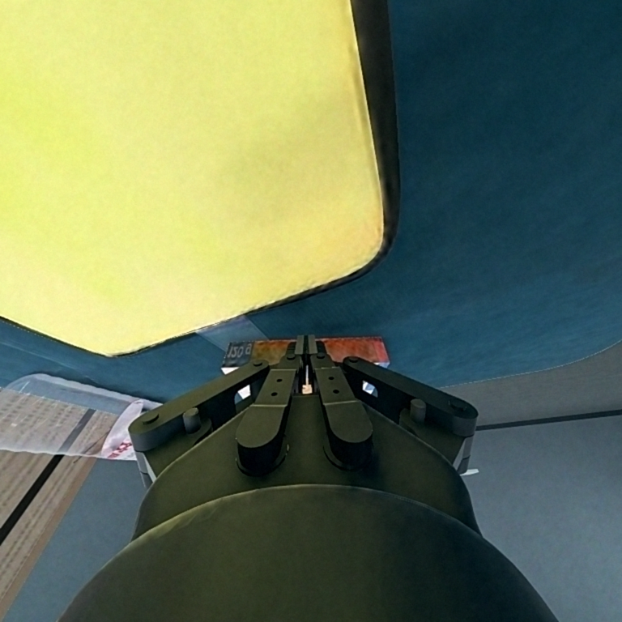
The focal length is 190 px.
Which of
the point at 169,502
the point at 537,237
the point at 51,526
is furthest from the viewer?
the point at 51,526

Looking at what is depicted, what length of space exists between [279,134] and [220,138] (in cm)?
2.4

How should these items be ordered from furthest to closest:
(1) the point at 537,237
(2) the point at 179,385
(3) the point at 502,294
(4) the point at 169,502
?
(2) the point at 179,385
(3) the point at 502,294
(1) the point at 537,237
(4) the point at 169,502

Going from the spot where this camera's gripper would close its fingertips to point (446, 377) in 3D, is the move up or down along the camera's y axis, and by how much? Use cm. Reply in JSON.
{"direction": "down", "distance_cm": 6.0}

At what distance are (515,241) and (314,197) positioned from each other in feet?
0.420

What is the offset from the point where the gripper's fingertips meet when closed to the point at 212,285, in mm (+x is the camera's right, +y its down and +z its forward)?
(-65, -48, -19)

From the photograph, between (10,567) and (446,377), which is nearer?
(446,377)

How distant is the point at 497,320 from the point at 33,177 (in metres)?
0.316

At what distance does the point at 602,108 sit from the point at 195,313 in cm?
23.8

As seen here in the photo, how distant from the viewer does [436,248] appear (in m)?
0.120

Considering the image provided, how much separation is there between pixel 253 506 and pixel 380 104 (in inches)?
4.59

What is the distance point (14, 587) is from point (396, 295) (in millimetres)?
1220

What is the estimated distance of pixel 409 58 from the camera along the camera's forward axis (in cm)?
6.7

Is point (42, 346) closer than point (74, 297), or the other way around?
point (74, 297)

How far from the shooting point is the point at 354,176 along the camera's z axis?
0.291ft

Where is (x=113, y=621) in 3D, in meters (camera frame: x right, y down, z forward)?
(-0.017, 0.027, 0.017)

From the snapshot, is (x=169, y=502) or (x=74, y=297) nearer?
(x=169, y=502)

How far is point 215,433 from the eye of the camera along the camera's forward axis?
6.3 cm

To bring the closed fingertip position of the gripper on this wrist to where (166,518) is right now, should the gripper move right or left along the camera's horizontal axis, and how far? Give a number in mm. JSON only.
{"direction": "left", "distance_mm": 28}

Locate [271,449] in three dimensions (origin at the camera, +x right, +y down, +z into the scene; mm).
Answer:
(-10, 37, 51)

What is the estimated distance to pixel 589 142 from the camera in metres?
0.085

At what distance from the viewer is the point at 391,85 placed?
6.9cm

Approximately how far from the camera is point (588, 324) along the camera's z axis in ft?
0.602

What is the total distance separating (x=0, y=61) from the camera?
63 millimetres

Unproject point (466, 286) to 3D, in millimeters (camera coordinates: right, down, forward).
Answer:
(117, -19, 144)

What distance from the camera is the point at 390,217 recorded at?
102 mm

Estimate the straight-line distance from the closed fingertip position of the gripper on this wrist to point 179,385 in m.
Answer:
0.212
